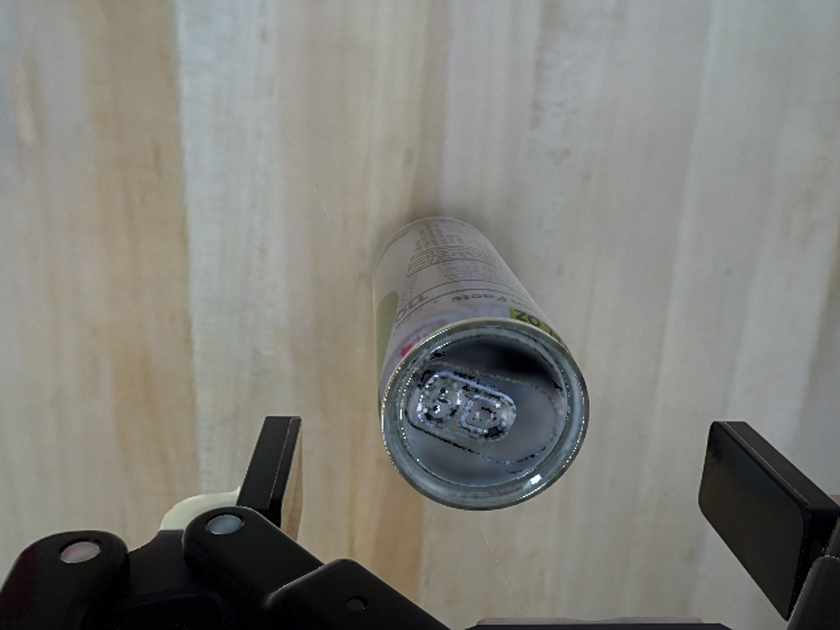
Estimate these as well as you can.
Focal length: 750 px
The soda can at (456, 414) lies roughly 1.6 centimetres from the fingertips.
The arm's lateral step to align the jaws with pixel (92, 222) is 13.8 centimetres left.
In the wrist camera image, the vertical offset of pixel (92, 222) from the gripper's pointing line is 2.3 centimetres up.
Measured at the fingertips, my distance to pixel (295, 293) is 15.9 centimetres.
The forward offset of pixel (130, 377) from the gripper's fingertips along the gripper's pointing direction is 14.7 centimetres.
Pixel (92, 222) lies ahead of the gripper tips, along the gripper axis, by 14.6 centimetres.
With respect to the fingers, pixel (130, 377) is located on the left.
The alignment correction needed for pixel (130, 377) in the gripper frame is 13.1 centimetres left and 4.3 centimetres down.
